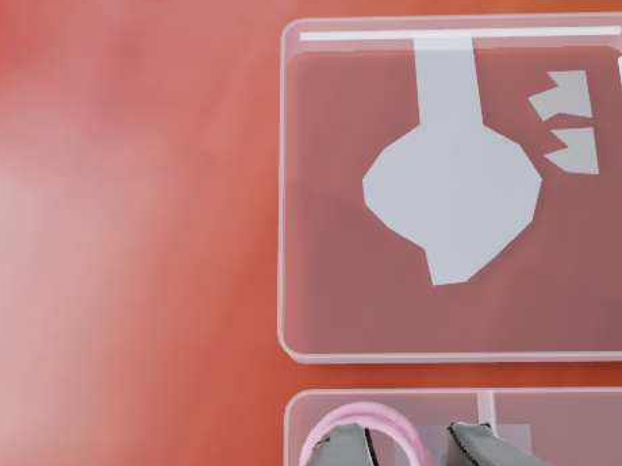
[request] I'd like to know the distance between the pink rubber band at pixel (423, 455) and pixel (369, 409). Measure in millimeters. Just the number.
[reply] 11
[request] How far away does the pink rubber band at pixel (423, 455) sit from the point where this was shot? Measure in millimeters. Just the number.
[reply] 107
[request] Tell me how far into the scene pixel (369, 409) sits, measured from the camera. Measure in millimeters. Just the number.
[reply] 109
